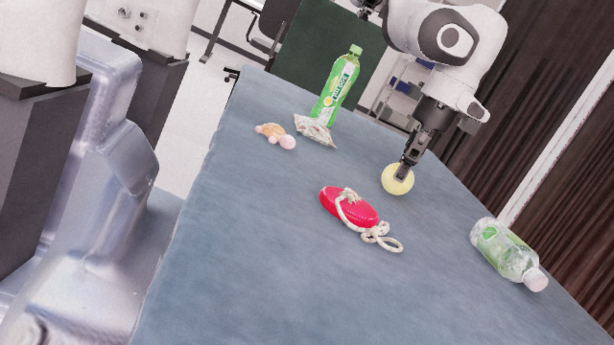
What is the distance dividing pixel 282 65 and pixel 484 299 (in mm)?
1661

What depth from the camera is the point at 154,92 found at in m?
1.071

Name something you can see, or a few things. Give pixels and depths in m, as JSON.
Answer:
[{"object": "green drink bottle", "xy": [336, 91], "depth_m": 1.175}, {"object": "toy turtle", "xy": [284, 140], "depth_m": 0.866}, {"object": "snack bag", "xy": [309, 127], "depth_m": 1.036}, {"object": "clear plastic bottle", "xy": [520, 261], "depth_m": 0.769}, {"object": "red round toy", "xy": [340, 202], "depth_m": 0.699}]

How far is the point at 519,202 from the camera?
1.319 m

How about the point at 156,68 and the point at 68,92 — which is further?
the point at 156,68

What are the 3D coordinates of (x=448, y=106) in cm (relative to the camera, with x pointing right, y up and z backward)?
(25.6, 11.9, -86.2)

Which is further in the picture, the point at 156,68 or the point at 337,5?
the point at 337,5

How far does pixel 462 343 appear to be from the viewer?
52.7cm

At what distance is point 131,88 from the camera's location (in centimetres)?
91.2

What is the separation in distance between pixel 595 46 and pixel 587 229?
0.514m

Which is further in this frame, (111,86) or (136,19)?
(136,19)

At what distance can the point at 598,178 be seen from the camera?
112.1 cm

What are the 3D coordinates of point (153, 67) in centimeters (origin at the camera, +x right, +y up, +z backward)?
(-34.1, 23.3, -105.5)

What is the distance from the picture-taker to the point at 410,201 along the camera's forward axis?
953 mm

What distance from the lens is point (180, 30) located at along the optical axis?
106.4 centimetres

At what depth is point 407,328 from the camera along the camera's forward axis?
1.643 ft

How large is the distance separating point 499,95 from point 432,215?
2.486 feet

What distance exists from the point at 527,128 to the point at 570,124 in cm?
13.9
